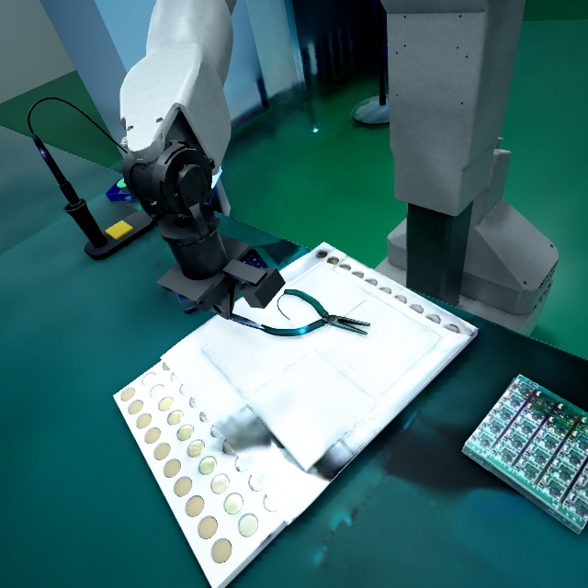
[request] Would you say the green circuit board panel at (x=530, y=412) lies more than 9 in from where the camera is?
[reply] yes
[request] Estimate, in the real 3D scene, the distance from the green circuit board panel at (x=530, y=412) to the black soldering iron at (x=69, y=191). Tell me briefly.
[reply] Best guess: 32.5 in.
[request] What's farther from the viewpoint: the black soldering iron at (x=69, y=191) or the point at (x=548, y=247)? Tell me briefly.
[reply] Looks like the point at (x=548, y=247).
